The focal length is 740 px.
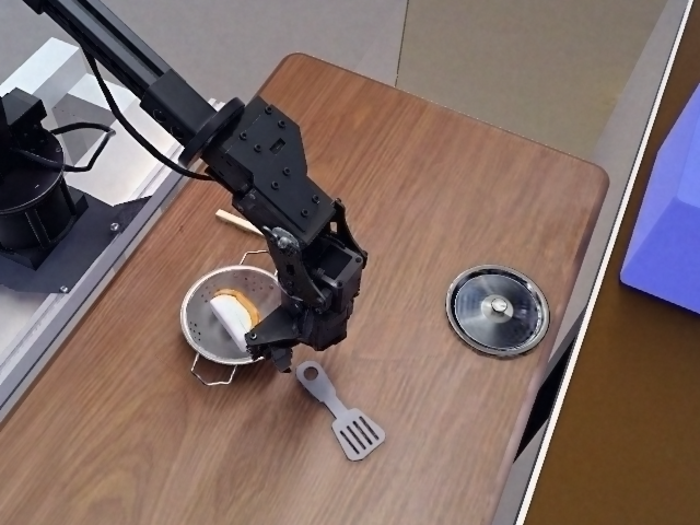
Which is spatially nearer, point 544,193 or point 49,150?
point 49,150

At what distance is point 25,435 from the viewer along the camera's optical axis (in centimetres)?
60.4

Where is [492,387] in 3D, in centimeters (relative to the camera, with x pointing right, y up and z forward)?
(12.6, -11.0, 65.2)

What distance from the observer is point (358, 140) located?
80.2 cm

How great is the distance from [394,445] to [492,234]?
0.803 ft

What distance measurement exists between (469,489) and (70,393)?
0.343 m

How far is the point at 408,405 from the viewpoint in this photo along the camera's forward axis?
2.094 ft

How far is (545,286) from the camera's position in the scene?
2.342 ft

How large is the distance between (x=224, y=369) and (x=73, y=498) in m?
0.156

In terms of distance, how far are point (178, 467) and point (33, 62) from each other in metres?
0.535

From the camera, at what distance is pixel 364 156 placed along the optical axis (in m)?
0.790

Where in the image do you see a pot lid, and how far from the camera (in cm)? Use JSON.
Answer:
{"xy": [491, 326], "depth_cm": 68.2}

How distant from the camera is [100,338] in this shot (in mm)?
656

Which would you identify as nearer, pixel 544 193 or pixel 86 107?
pixel 544 193

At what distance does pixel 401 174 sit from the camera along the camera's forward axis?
30.70 inches

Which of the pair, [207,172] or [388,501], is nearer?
[207,172]

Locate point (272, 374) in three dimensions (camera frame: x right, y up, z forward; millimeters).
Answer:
(-67, -98, 647)

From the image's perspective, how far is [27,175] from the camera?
653 millimetres

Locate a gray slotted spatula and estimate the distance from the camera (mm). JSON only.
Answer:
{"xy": [318, 386], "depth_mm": 639}
